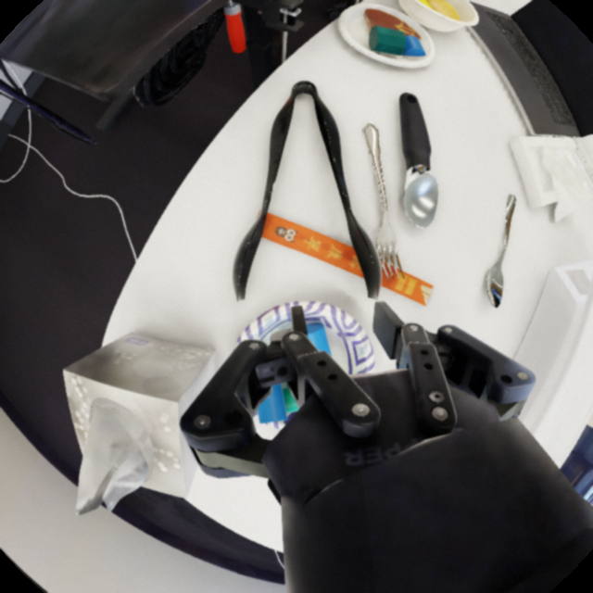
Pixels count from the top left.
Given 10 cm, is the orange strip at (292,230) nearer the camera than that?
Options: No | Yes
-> No
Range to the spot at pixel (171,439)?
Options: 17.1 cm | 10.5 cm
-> 17.1 cm
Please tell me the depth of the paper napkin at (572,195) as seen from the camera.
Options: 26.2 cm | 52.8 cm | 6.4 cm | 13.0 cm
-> 26.2 cm
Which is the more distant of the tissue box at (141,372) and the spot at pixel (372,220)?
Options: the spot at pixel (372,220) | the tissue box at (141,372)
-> the spot at pixel (372,220)
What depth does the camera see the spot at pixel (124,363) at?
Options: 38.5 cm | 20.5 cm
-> 20.5 cm
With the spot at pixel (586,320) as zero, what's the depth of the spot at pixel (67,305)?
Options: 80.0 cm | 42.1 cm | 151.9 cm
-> 80.0 cm
